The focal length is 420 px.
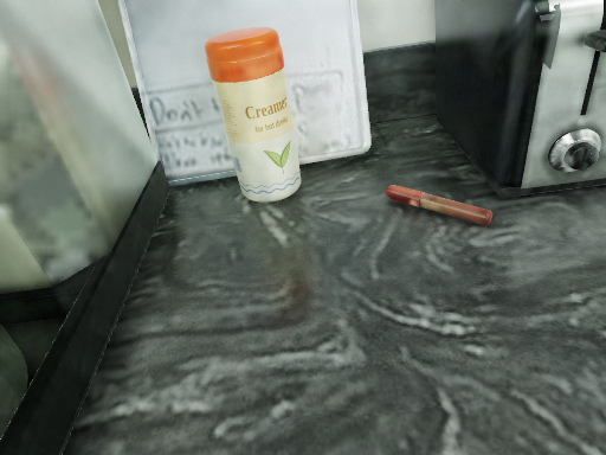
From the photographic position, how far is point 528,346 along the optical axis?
280mm

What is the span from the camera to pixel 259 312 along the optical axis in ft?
1.11

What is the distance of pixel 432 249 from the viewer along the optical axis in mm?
374

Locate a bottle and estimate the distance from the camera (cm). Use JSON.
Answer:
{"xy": [255, 132], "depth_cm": 42.2}

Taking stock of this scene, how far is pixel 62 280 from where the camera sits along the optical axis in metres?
0.33

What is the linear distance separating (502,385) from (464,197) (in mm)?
220

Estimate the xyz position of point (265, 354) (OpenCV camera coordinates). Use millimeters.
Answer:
(-27, 92, 304)

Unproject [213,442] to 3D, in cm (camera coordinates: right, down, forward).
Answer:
(-5.4, 13.1, 25.5)

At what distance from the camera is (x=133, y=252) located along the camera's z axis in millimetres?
396

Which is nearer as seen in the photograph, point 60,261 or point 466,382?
point 466,382

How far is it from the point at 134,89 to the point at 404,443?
1.760 feet

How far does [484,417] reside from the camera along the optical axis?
246 millimetres

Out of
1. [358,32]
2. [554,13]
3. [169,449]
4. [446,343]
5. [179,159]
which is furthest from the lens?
[179,159]

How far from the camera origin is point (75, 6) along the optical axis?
0.36 metres

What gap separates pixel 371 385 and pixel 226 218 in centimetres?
25.4

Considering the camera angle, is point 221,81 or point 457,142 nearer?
point 221,81

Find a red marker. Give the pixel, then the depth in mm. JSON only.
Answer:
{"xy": [427, 202], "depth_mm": 414}

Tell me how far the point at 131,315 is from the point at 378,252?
8.69 inches

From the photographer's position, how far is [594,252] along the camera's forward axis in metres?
0.34
